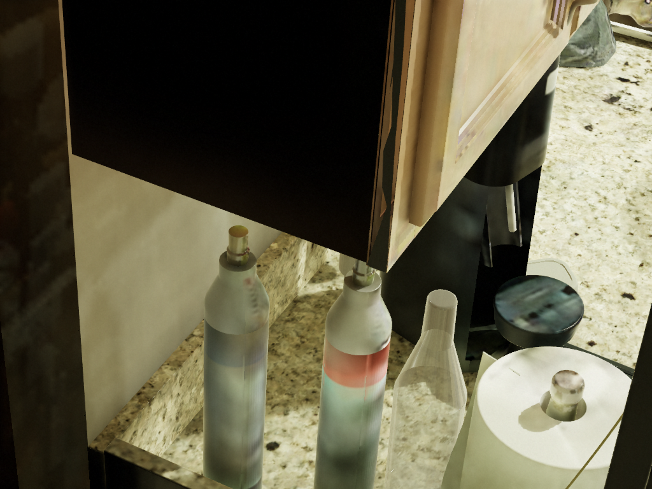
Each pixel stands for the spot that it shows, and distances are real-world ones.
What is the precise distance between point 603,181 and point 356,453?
30.81 inches

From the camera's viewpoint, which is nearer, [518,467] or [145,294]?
[518,467]

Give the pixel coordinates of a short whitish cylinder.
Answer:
(566, 396)

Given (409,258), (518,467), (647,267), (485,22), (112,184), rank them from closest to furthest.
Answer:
(485,22), (518,467), (112,184), (409,258), (647,267)

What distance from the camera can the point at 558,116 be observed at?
2244mm

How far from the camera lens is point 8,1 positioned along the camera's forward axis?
1136 mm

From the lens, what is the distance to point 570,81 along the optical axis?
7.622 ft

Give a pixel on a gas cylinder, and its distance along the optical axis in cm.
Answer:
(236,322), 141.3 cm

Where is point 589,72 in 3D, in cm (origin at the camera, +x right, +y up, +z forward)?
(42.2, 27.4, 234.7)

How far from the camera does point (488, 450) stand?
131.4 cm

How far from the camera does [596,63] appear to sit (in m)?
2.36

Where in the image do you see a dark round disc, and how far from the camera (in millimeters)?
(527, 308), 1740 millimeters

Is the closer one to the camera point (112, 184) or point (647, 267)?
point (112, 184)

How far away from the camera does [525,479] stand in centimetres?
129.3

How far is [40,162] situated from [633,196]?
42.47 inches

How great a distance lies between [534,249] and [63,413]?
2.543ft

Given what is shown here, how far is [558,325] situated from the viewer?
1718mm

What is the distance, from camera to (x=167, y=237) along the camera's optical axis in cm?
152.9

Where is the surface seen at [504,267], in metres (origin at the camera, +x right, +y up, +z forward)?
(0.220, -0.028, 1.805)

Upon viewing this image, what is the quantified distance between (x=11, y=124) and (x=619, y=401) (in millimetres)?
595
